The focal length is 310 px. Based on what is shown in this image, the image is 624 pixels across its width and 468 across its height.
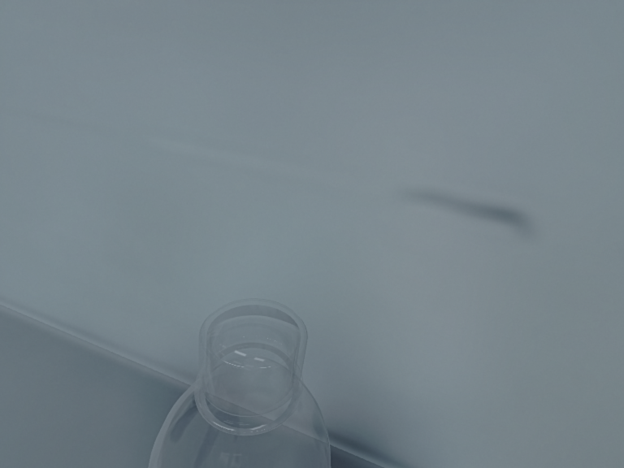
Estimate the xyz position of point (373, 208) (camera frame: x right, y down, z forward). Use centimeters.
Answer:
(4.0, -1.7, 19.9)

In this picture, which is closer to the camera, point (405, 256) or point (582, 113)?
point (582, 113)

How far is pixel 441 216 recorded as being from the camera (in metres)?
0.188

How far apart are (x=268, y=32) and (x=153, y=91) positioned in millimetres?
97

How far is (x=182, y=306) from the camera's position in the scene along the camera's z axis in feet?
0.934

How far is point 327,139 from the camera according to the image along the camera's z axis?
19.4cm

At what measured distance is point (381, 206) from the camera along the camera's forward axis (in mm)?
197

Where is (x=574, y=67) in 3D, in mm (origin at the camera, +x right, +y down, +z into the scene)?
(125, -79, 147)

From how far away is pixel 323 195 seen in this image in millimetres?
207

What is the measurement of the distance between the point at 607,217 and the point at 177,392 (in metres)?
0.367

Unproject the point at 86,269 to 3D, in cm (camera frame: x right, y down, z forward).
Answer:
(-22.7, 3.6, 31.0)

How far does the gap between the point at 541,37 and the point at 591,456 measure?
0.263 m

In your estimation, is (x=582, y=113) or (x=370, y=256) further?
(x=370, y=256)

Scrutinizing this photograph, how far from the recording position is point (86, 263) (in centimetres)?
30.8

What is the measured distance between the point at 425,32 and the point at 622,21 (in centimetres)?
8.3

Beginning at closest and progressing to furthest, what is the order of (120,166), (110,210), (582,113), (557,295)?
(582,113)
(557,295)
(120,166)
(110,210)

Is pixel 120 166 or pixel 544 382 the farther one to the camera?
pixel 120 166

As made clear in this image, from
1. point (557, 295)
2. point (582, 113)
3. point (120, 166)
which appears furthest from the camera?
point (120, 166)

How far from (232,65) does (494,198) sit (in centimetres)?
17.9

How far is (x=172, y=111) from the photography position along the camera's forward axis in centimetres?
22.2

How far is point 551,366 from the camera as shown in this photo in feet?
0.645

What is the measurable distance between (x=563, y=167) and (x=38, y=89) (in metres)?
0.378

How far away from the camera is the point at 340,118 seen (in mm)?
187
